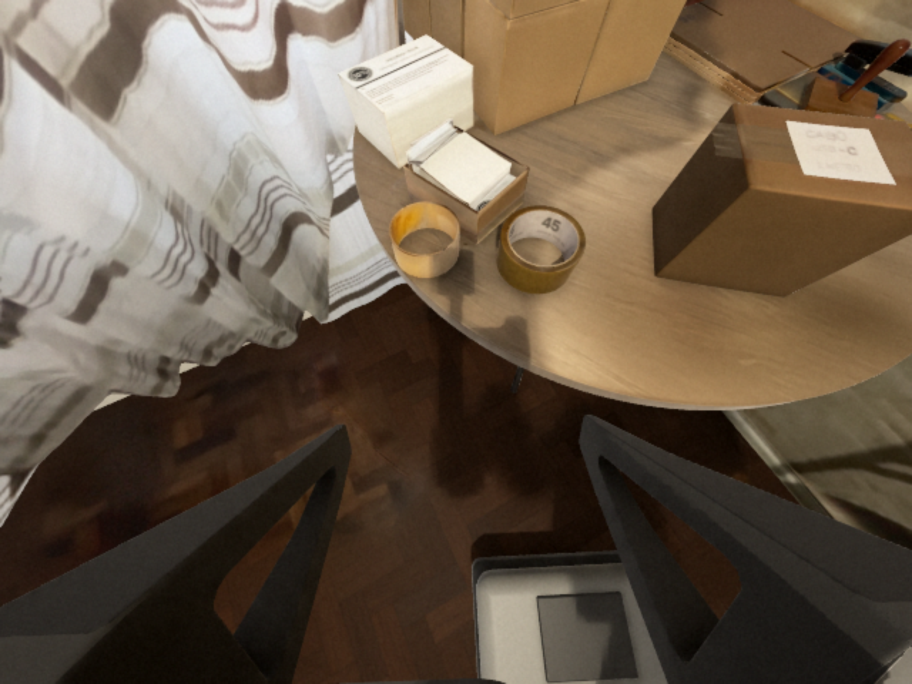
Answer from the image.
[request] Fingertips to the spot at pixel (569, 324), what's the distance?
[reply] 26 cm
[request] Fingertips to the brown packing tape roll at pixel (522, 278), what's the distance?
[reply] 25 cm
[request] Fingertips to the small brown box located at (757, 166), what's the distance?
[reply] 33 cm
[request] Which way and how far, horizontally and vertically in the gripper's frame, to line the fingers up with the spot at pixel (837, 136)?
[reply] 33 cm right, then 13 cm up
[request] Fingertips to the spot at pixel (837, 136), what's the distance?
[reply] 42 cm
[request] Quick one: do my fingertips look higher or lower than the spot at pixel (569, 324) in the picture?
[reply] lower
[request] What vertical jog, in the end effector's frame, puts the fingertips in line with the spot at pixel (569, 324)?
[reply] 5 cm down
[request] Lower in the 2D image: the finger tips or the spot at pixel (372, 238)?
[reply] the finger tips
